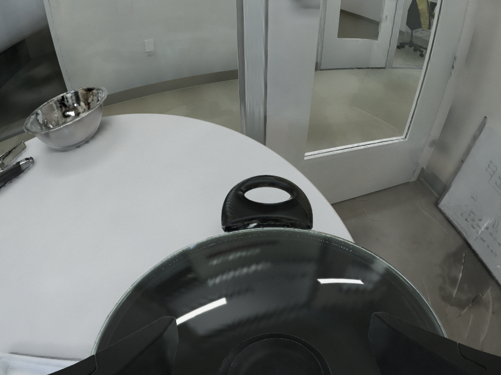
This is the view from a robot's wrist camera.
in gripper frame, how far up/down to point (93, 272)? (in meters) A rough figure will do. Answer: 0.08 down
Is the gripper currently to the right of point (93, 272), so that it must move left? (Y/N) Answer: Y.
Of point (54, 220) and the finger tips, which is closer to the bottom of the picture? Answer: The finger tips.
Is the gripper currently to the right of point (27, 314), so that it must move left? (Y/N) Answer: Y.
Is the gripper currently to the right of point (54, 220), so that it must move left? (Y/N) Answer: Y.
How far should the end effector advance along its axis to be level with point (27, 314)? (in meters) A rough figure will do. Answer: 0.16
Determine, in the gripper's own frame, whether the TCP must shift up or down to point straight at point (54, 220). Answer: down
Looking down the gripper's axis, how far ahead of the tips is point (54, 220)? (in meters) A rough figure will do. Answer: 0.29
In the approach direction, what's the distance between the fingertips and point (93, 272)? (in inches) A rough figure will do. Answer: 9
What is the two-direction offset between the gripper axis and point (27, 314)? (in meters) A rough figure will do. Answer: 0.29 left, 0.13 down
